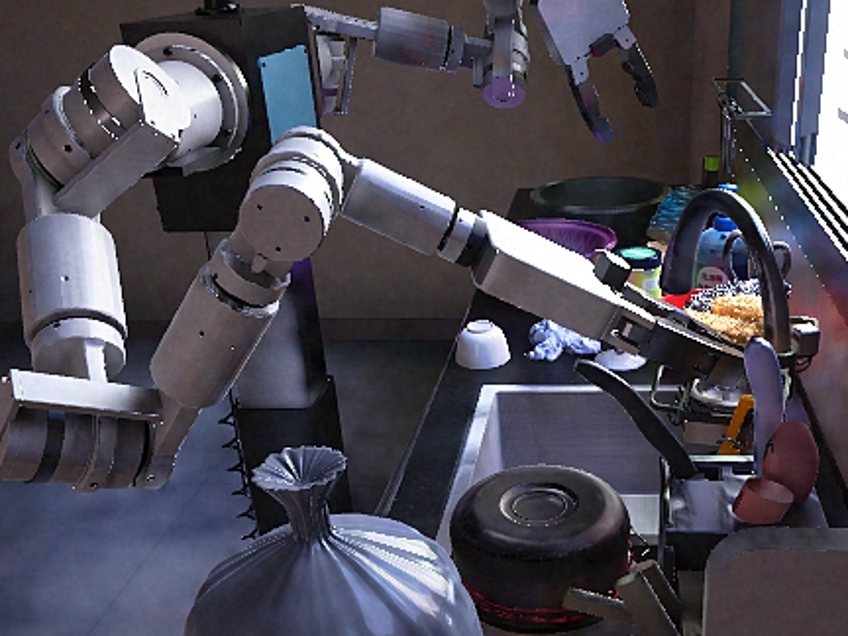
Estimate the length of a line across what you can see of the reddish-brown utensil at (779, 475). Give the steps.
Actual size ≈ 3.9 cm
Edges: (761, 465), (811, 492)
Size in pixels = sqrt((811 - 761)^2 + (492 - 465)^2) = 57 px
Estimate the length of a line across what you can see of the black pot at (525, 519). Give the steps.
Actual size ≈ 21.2 cm
Edges: (510, 469), (585, 627)
Size in pixels = sqrt((585 - 510)^2 + (627 - 469)^2) = 175 px
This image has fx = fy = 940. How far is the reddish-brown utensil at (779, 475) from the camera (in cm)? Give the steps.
Distance from the camera = focal length * actual size / size in pixels = 940 * 3.9 / 57 = 64.3 cm
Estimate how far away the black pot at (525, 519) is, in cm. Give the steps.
Distance from the camera = focal length * actual size / size in pixels = 940 * 21.2 / 175 = 113.9 cm
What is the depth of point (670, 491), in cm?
69.2
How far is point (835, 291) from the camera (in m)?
1.144
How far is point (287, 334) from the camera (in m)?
1.498
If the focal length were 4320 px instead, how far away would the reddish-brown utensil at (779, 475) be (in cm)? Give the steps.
Distance from the camera = focal length * actual size / size in pixels = 4320 * 3.9 / 57 = 295.6 cm
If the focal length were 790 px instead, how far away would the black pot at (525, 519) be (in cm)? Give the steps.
Distance from the camera = focal length * actual size / size in pixels = 790 * 21.2 / 175 = 95.7 cm
